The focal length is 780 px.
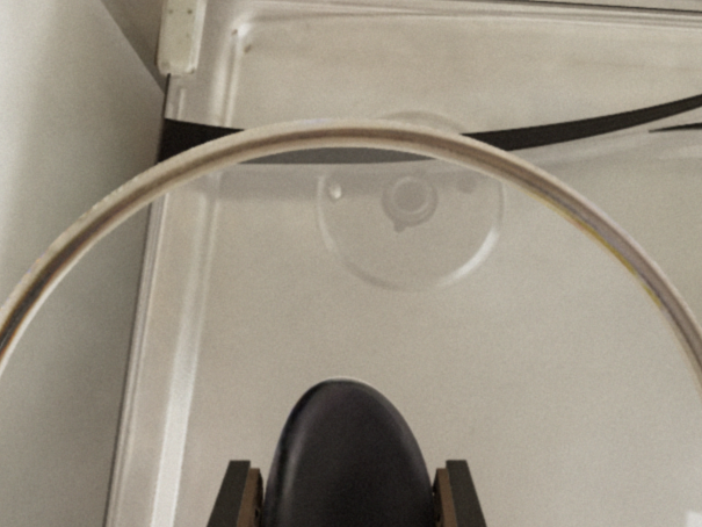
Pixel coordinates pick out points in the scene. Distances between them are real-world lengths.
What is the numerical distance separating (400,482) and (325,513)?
0.016m

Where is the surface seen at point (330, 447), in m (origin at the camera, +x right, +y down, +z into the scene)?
(-0.004, 0.036, 0.152)

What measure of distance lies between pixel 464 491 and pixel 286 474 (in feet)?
0.111

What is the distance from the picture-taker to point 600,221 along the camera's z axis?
0.201 m

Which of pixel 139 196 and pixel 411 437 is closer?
pixel 411 437

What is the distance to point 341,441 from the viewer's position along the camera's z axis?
152 millimetres

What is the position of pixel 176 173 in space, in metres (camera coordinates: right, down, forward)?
(-0.045, -0.023, 0.205)

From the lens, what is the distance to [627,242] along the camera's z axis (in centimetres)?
20.0

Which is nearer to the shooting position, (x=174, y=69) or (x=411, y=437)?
(x=411, y=437)

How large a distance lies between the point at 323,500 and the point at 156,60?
0.292 metres

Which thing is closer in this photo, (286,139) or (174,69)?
(286,139)

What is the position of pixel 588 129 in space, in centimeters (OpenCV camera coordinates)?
(11.3, -6.4, 37.2)

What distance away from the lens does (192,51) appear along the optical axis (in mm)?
387

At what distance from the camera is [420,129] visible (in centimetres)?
20.6

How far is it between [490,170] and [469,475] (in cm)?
8.6

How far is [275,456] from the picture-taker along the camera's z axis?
0.150 metres

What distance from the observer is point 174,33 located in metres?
0.389

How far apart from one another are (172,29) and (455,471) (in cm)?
30.4

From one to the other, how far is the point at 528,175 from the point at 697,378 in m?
0.067

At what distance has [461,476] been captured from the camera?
5.94 inches

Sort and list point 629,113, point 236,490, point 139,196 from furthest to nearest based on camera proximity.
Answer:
point 629,113
point 139,196
point 236,490

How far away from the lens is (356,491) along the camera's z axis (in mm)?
151

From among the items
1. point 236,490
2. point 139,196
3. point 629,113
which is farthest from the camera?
point 629,113
